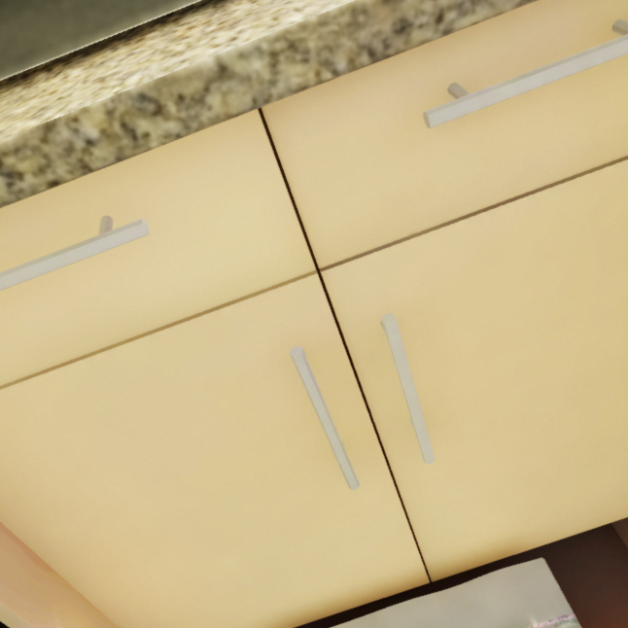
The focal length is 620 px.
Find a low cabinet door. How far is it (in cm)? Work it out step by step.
Position in the image: (260, 456)
Opposite edges: (32, 550), (373, 426)
Span in the image = sqrt((373 - 32)**2 + (550 - 426)**2) = 363 px
Physical span ~ 38.2 cm
Depth = focal length * physical span / span in the image = 620 * 38.2 / 363 = 65.2 cm
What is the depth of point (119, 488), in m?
0.617
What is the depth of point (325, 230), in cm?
48.1
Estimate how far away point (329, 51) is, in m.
0.365
